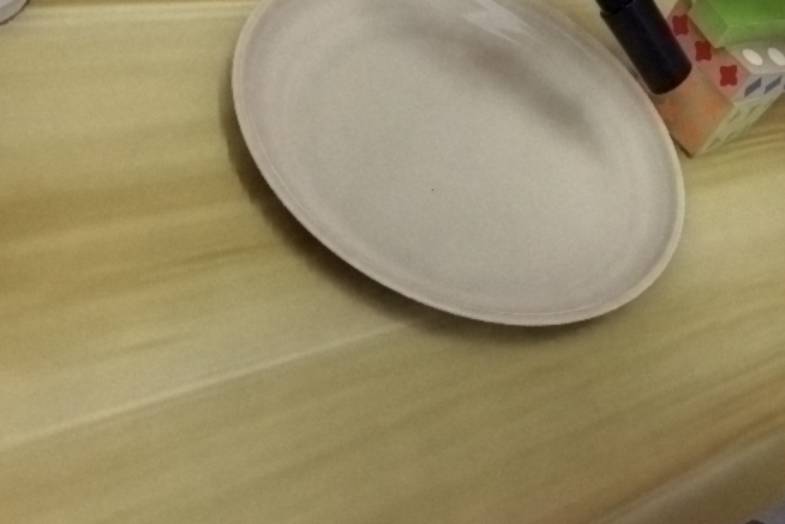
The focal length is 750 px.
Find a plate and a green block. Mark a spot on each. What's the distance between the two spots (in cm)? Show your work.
Plate: at (346, 75), depth ≈ 32.1 cm
Green block: at (737, 14), depth ≈ 34.2 cm
Difference in the image plane ≈ 17.6 cm
Depth difference = 34.2 - 32.1 = 2.1 cm
Distance = sqrt(difference in the image plane^2 + depth difference^2) = sqrt(17.6^2 + 2.1^2) = 17.7 cm
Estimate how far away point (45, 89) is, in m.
0.268
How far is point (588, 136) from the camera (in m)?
0.362
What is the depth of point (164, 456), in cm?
22.4
